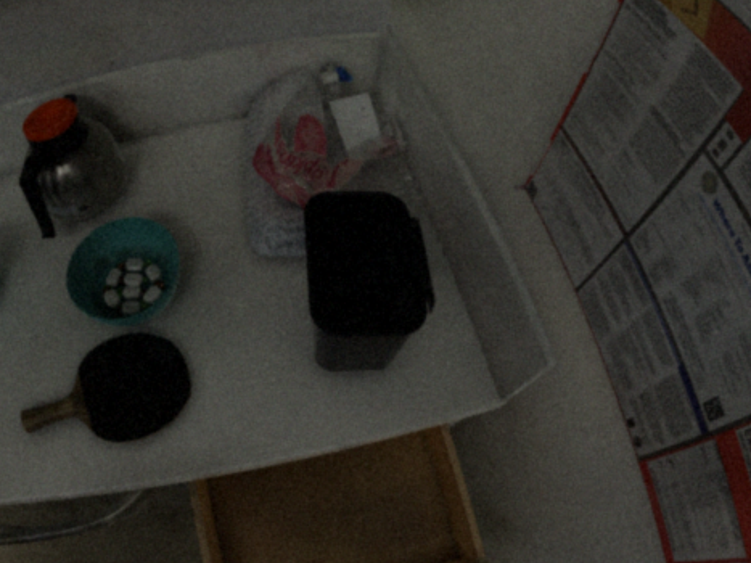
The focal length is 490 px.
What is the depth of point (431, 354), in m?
0.664
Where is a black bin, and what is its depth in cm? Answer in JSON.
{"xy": [359, 309], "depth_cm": 68.9}
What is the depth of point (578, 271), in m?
0.430
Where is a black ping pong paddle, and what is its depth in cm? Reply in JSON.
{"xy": [127, 383], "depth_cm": 62.3}
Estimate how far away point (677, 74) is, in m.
0.250
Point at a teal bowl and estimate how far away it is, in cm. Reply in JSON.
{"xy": [137, 237], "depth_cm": 70.4}
